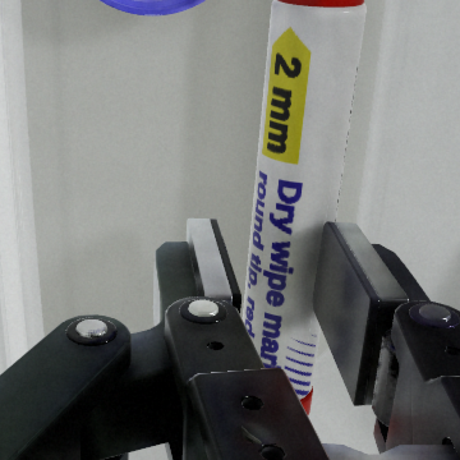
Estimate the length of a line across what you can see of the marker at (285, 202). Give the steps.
Physical size ≈ 1.8 cm
Edge pixels: (254, 198), (337, 209)
Size in pixels = √((337 − 254)² + (209 − 198)²) = 84 px
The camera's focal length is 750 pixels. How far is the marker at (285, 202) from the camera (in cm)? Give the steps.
Depth = focal length × physical size ÷ size in pixels = 750 × 1.8 ÷ 84 = 16.1 cm
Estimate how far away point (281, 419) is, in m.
0.088
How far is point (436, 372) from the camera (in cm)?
10.6
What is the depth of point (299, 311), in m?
0.168
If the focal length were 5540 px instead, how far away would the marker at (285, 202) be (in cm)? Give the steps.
Depth = focal length × physical size ÷ size in pixels = 5540 × 1.8 ÷ 84 = 118.7 cm
